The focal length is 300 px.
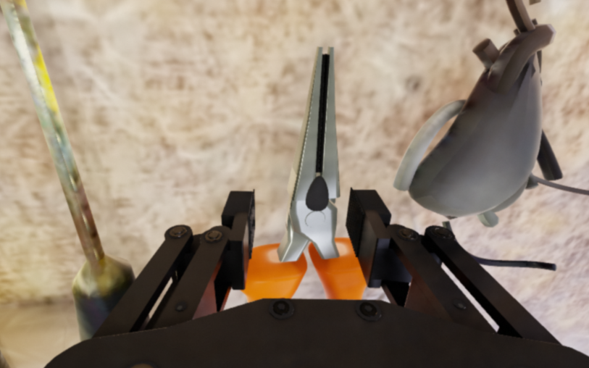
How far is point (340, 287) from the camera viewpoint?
0.382ft

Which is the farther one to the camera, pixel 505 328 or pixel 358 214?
pixel 358 214

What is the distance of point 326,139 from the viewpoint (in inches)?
3.63

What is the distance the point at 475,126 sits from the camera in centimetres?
9.3

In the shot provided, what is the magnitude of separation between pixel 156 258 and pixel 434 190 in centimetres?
8.0

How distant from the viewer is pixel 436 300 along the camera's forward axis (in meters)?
0.07

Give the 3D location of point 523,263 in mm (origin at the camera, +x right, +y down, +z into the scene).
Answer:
(86, 30, 120)

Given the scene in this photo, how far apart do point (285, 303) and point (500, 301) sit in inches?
1.78

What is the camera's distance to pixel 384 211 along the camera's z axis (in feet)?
0.32

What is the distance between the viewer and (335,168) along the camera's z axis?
9.7 centimetres

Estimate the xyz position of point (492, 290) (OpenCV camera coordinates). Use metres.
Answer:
(0.043, 0.023, 0.069)

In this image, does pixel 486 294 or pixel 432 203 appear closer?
pixel 486 294

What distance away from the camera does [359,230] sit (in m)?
0.10

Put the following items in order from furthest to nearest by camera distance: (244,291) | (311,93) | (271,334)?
(244,291), (311,93), (271,334)

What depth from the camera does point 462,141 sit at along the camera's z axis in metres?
0.09

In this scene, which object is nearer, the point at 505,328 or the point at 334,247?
the point at 505,328

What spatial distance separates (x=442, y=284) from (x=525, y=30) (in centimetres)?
8.1

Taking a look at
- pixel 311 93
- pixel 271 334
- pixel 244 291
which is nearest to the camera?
pixel 271 334

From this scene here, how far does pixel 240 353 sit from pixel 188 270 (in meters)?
0.03

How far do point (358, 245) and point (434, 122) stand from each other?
0.05 m

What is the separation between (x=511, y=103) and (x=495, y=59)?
0.049 ft

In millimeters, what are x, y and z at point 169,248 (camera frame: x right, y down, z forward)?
(-32, 17, 77)

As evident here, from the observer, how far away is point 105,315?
97 millimetres
